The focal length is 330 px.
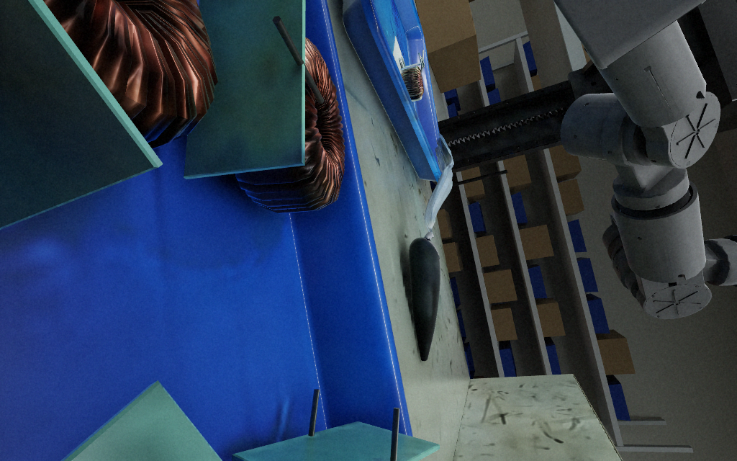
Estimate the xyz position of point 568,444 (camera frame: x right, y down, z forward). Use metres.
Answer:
(0.165, 0.176, 0.276)

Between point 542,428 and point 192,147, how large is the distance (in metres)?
0.364

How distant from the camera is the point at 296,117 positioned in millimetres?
73

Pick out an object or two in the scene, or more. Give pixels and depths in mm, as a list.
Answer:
- coil (415,91): 394 mm

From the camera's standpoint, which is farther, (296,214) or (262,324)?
(296,214)

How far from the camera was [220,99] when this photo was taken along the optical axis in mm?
78

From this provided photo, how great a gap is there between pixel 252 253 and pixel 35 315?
0.174ft

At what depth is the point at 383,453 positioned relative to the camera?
8.6cm

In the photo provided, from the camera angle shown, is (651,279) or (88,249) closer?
(88,249)

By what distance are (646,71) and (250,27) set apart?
27.5cm

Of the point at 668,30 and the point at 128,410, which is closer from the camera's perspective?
the point at 128,410

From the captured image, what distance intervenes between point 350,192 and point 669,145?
0.301 meters

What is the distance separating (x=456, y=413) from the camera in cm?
33.4

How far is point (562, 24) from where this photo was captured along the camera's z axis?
1249 mm

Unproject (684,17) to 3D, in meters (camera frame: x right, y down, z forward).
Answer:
(0.495, -0.333, 0.524)

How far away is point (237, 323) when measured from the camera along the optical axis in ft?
0.300

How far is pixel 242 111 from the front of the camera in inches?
3.01

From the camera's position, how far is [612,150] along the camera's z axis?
318 mm
